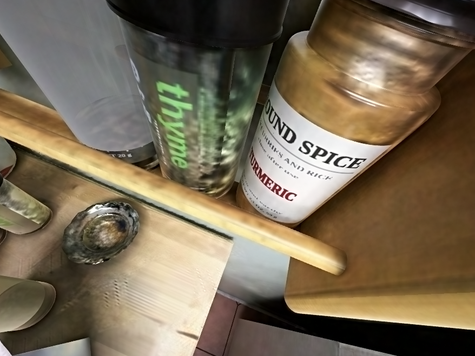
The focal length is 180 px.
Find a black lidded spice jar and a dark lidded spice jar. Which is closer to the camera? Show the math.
Black lidded spice jar: pixel (22, 207), depth ≈ 22.9 cm
Dark lidded spice jar: pixel (12, 294), depth ≈ 17.2 cm
Compare the depths: 17.2 < 22.9
Answer: dark lidded spice jar
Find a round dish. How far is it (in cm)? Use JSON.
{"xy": [110, 236], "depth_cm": 27.6}
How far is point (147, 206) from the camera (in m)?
0.316
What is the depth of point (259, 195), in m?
0.087
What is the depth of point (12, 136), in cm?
7.0
